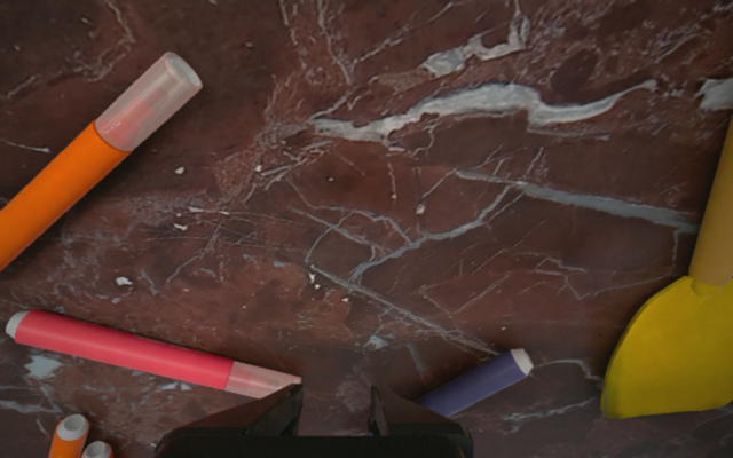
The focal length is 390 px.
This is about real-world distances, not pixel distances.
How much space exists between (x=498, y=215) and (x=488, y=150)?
0.100ft

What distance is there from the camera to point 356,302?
0.191 meters

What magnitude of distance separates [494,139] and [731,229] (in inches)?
4.01

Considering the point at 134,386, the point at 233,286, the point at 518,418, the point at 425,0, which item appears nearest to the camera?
the point at 425,0

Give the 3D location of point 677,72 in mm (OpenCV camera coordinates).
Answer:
(113, -57, 144)

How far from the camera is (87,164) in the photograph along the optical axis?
13.7 cm

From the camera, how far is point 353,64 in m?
0.138

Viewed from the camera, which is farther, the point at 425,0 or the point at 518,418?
the point at 518,418

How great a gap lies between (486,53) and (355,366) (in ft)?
0.533

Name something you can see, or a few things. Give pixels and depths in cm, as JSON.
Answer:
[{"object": "purple pen", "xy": [442, 399], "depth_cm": 21.1}, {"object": "red pen", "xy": [141, 358], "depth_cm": 18.5}, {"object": "orange pen", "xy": [56, 189], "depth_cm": 14.1}]

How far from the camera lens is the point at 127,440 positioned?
236mm

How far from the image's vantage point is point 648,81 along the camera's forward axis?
14.5 cm

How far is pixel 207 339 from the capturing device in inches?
7.83

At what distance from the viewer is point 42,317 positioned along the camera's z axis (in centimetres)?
17.9

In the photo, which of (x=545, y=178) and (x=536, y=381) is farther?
(x=536, y=381)

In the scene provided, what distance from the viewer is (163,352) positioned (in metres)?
0.189

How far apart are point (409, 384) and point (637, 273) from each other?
128 mm

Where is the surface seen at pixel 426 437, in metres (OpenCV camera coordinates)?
(0.014, 0.048, 0.091)
